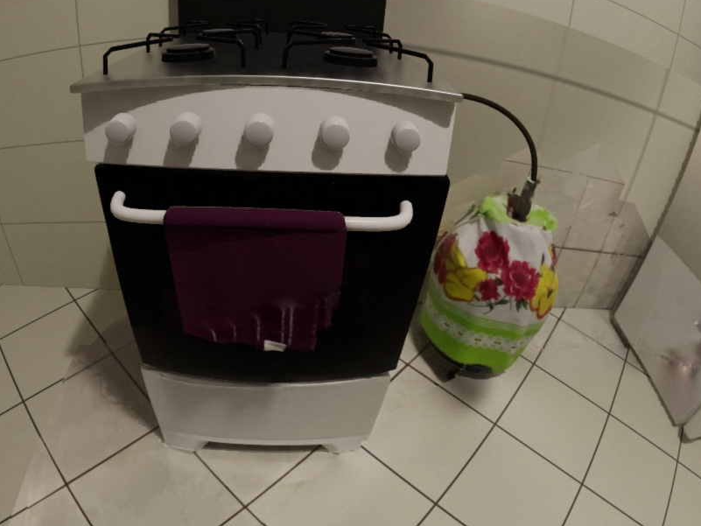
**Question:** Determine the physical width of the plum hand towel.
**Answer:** around 9.1 inches

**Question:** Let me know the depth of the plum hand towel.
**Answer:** around 21.6 inches

